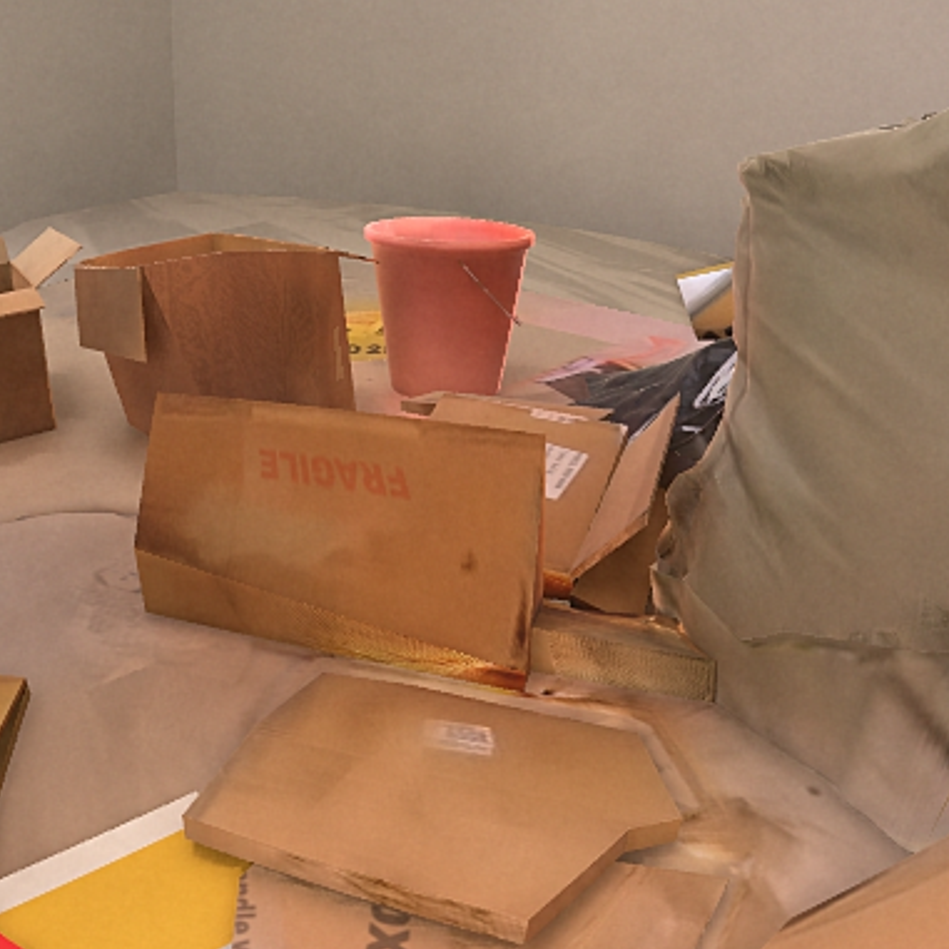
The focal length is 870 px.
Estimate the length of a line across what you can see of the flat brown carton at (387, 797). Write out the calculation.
Physical span ≈ 31.1 cm
Opposite edges: (224, 763), (632, 849)
Span in pixels = √((632 − 224)² + (849 − 763)²) = 417 px
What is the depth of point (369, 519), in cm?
77.9
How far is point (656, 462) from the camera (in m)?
0.883
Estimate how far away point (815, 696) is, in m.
0.654
